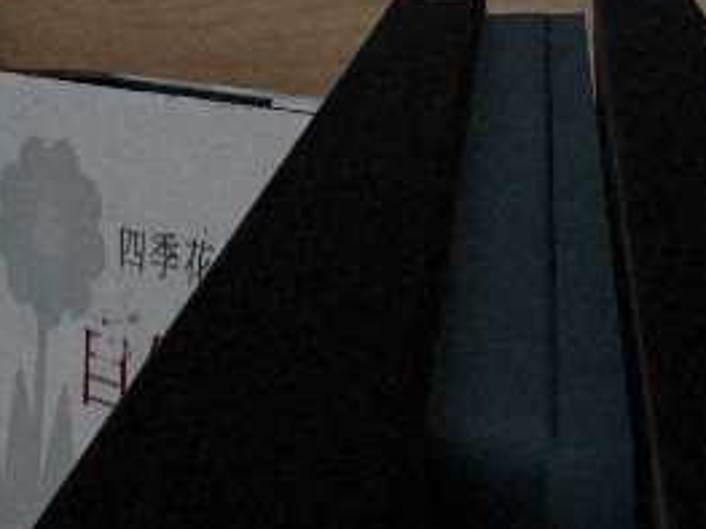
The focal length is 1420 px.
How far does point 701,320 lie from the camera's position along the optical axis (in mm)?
33

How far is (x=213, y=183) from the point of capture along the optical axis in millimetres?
269

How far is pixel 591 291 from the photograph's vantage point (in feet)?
0.124

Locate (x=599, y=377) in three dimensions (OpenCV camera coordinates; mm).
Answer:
(6, 3, 33)

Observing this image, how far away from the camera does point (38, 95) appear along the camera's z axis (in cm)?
30.6

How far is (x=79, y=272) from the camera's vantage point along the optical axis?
0.301m

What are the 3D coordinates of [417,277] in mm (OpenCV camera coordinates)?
(2, 0, 37)

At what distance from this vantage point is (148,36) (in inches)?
13.44

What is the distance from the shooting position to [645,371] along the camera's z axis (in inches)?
1.26

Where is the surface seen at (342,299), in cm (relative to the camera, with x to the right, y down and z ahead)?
(0.0, 0.1, 3.6)

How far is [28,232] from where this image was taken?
12.33 inches

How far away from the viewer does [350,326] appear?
1.36 inches

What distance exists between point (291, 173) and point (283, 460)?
1.7 cm
